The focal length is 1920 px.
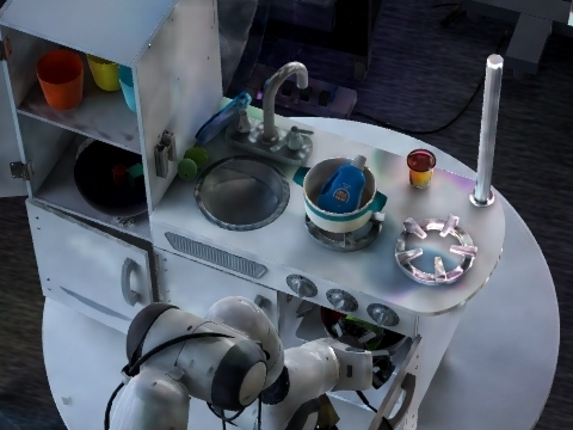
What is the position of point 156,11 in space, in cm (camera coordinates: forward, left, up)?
(308.0, 20.8, 32.7)

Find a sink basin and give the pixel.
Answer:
(222, 196)

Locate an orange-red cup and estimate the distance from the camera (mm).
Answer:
(57, 77), 3258 mm

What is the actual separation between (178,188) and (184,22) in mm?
331

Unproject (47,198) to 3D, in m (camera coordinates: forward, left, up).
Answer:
(3.437, 0.429, 0.029)

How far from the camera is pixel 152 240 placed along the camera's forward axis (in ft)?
11.092

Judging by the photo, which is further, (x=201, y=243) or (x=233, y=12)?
(x=233, y=12)

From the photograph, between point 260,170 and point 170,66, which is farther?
point 260,170

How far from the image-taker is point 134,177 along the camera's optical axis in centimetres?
341.0

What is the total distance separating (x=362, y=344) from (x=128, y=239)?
0.706m

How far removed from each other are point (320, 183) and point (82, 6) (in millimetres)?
521

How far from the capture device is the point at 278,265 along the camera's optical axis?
324.5cm

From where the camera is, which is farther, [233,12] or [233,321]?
[233,12]

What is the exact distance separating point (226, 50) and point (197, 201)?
1688mm

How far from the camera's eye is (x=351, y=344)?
3197 millimetres

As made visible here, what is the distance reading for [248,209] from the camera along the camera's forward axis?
3.386m

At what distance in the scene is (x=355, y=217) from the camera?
10.514ft

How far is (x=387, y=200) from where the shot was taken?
331.6 centimetres

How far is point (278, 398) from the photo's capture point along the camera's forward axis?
9.972 ft
